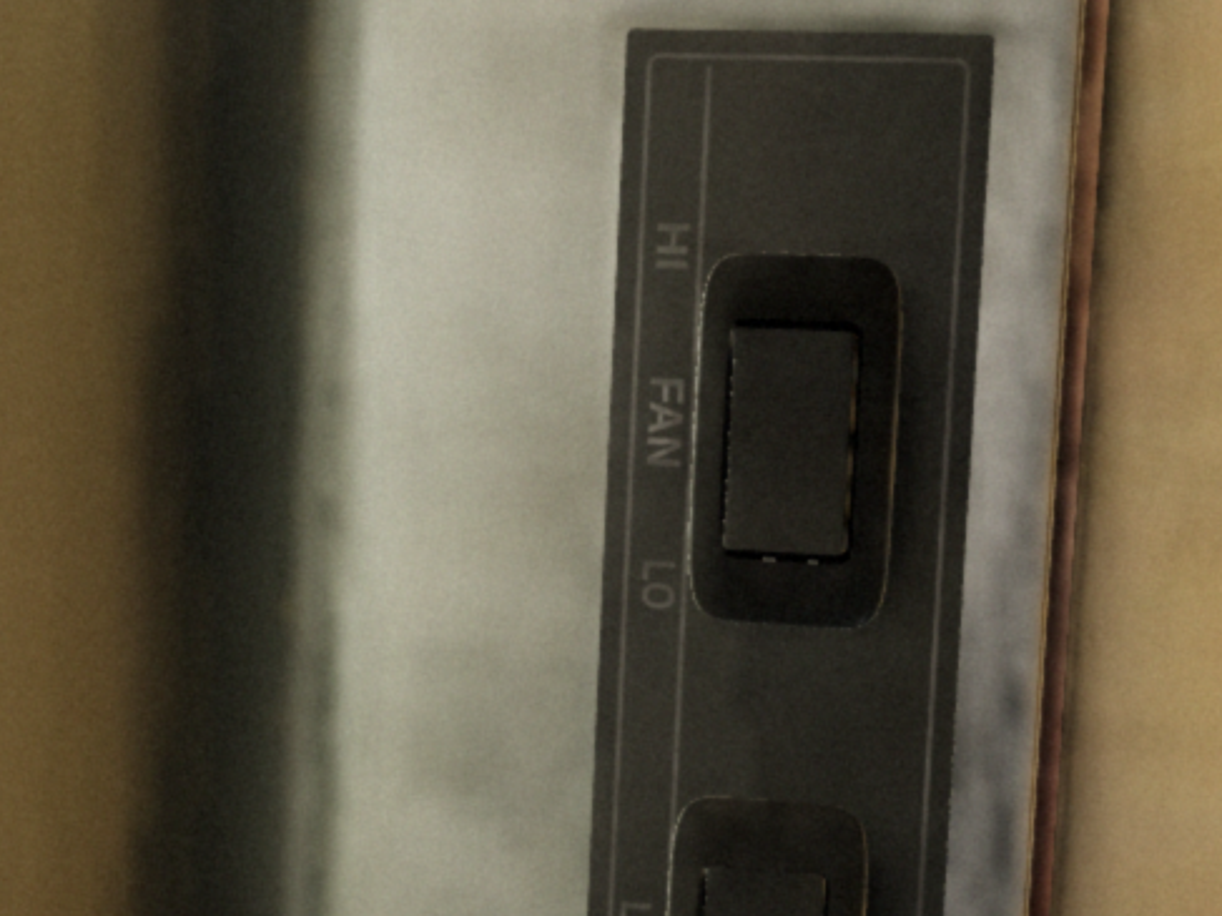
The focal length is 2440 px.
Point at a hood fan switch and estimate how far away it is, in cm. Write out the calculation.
Location: (811, 422)
Opposite edges: (785, 552), (796, 328)
Span in the image = √((796 − 785)² + (552 − 328)²) = 224 px
Physical span ≈ 1.8 cm
Depth = focal length × physical span / span in the image = 2440 × 1.8 / 224 = 19.6 cm
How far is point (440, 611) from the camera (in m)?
0.21
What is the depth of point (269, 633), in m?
0.21
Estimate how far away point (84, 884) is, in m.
0.19
